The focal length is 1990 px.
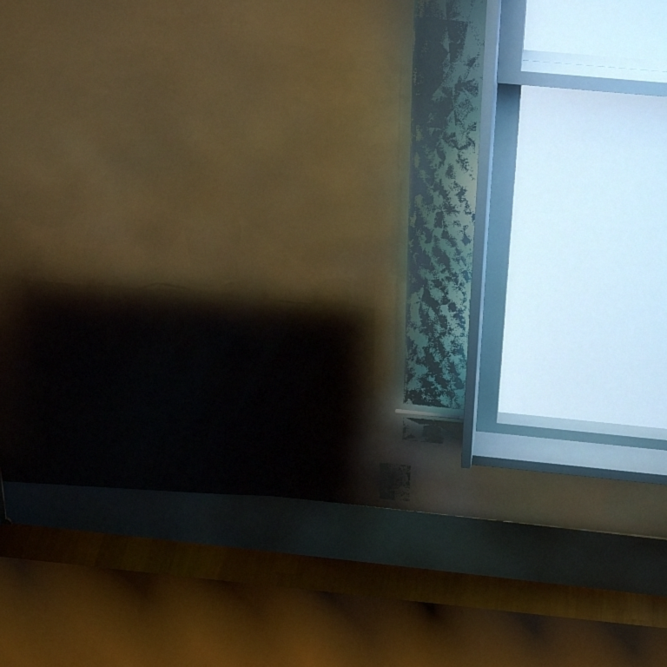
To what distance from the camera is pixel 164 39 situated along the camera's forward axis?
366.4 centimetres

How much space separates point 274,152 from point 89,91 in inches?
14.45

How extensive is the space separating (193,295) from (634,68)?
3.507ft

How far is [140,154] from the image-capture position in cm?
384.4

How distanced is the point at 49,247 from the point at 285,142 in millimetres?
581

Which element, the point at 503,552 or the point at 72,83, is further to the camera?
the point at 503,552

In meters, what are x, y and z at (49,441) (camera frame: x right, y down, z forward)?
(-0.628, 0.239, 4.400)

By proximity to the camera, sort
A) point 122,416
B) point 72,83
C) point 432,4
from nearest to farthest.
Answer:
point 432,4
point 72,83
point 122,416

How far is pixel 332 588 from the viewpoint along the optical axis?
4438mm

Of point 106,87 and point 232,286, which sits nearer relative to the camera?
point 106,87

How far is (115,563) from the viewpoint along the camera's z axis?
177.03 inches

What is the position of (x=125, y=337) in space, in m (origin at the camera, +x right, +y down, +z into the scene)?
(-0.436, 0.008, 4.163)

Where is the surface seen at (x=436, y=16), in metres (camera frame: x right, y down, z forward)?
(0.184, -0.565, 3.546)

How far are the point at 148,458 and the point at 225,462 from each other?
0.566 ft

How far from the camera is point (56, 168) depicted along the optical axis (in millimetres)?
3899

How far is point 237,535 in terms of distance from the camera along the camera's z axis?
4505 mm

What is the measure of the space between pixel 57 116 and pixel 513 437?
3.719 ft

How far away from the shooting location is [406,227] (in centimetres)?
386.2

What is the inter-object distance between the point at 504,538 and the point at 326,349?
0.638m

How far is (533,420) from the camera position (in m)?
4.086

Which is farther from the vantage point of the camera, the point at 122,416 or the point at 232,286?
the point at 122,416

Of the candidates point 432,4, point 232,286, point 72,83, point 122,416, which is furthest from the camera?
point 122,416

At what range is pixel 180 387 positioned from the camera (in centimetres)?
423.4
